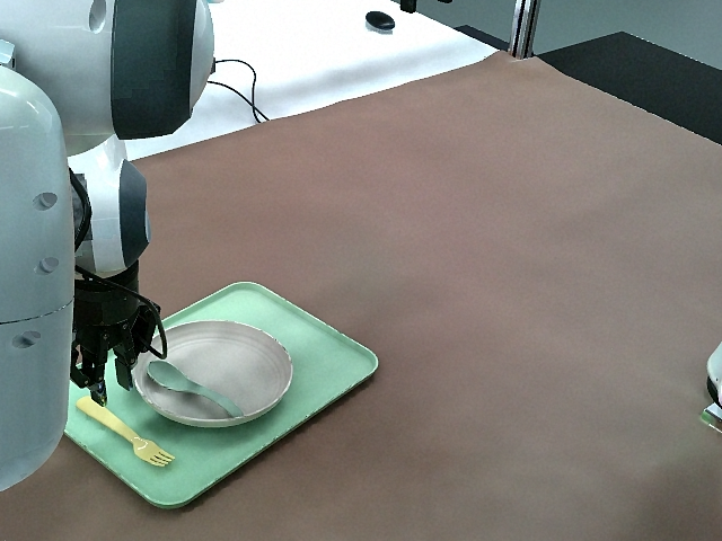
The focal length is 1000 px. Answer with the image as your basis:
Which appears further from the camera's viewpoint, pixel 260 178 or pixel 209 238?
pixel 260 178

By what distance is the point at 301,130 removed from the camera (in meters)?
1.898

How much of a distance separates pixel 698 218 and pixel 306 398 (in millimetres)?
875

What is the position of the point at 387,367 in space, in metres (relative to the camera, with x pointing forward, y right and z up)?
(1.324, 0.035, -0.129)

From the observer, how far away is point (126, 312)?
1043 millimetres

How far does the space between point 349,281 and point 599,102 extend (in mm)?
938

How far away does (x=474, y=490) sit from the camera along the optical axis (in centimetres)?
115.2

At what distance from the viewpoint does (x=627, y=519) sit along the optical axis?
3.737 feet

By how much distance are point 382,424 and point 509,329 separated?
287 mm

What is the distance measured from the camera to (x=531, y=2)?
7.291ft

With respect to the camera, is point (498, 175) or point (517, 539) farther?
point (498, 175)

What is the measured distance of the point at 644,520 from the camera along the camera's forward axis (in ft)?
3.740

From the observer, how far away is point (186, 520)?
1074mm

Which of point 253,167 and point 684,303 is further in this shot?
point 253,167

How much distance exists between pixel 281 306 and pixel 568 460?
0.450 m

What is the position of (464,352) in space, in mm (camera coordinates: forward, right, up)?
(1369, 142, -112)

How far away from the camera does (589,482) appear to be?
1.181 m
